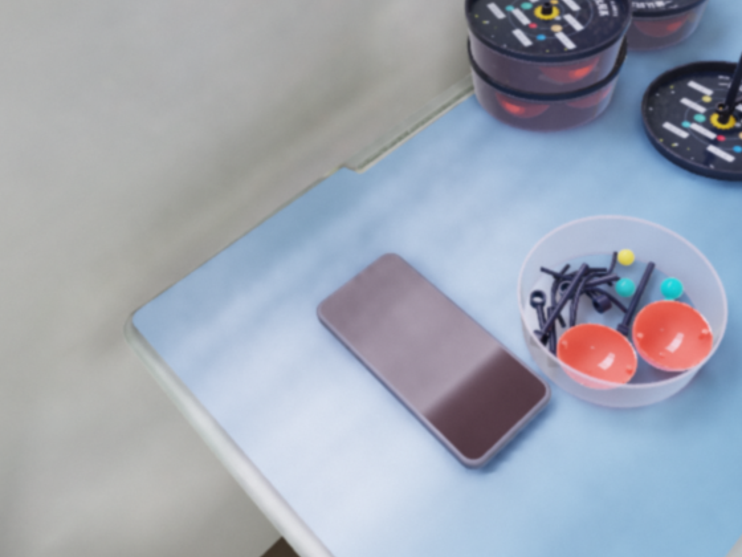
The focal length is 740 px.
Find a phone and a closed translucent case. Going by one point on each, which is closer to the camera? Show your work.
Phone: at (394, 305), depth ~ 49.8 cm
Closed translucent case: at (524, 112), depth ~ 58.3 cm
Depths: 49.8 < 58.3
Closer: phone
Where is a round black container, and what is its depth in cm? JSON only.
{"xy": [664, 37], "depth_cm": 63.8}
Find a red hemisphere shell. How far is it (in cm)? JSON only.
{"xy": [668, 338], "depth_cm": 47.1}
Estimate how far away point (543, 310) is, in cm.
48.8
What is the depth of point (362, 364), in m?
0.478
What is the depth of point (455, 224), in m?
0.548
